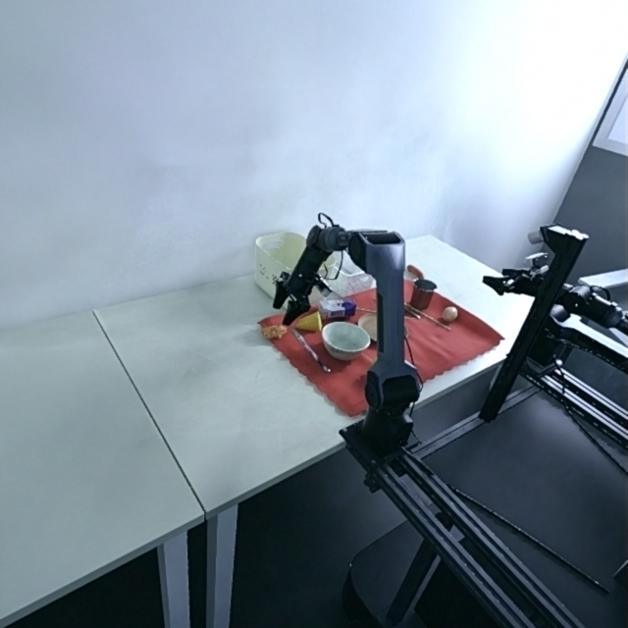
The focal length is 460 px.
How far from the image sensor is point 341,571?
150.4 centimetres

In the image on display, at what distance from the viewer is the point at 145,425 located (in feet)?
3.12

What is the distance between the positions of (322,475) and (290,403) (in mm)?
859

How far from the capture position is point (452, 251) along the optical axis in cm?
190.1

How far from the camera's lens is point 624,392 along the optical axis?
2.03m

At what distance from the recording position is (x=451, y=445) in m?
1.03

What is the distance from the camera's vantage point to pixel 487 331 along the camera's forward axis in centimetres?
138.6

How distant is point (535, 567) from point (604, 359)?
22.18 inches

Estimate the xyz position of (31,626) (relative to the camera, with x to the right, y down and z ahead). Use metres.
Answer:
(-0.777, 0.861, 1.265)

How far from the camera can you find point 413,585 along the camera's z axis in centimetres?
104.4

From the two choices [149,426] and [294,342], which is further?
[294,342]

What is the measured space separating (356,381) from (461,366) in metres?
0.32

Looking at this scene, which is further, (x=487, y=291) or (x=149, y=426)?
(x=487, y=291)

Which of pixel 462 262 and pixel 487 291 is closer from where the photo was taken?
pixel 487 291

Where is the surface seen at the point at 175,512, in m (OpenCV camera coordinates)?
(-0.243, 0.348, 0.805)

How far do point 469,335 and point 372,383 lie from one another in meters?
0.63

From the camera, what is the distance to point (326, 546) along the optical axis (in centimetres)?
156.7
